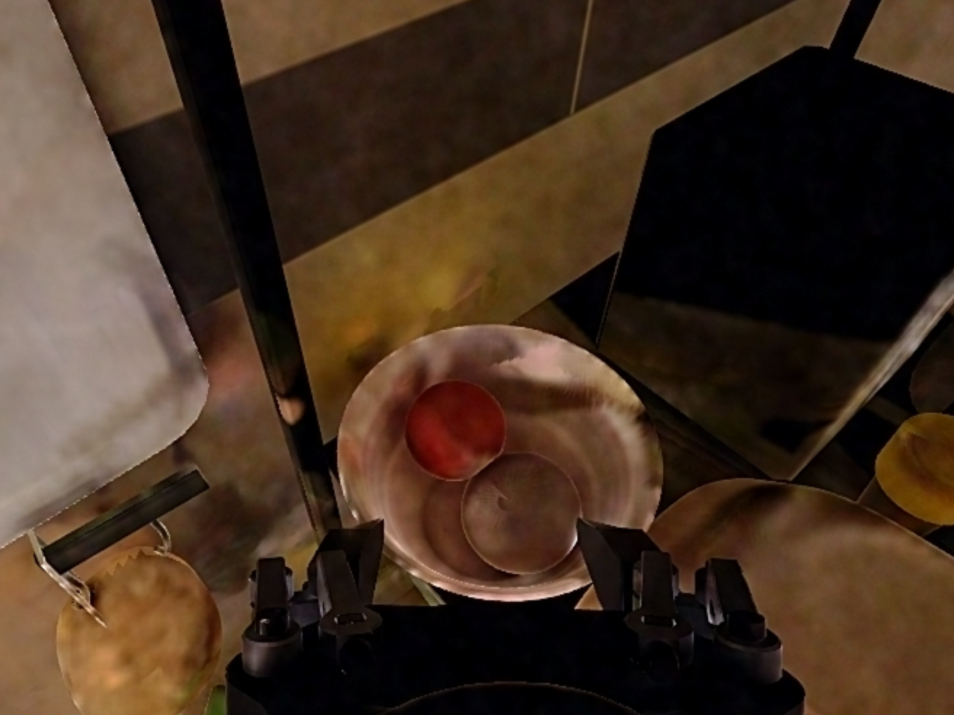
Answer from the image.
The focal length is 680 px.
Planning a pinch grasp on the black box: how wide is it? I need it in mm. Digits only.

152

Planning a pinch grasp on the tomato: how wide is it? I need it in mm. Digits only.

48

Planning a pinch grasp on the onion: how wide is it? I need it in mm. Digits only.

54

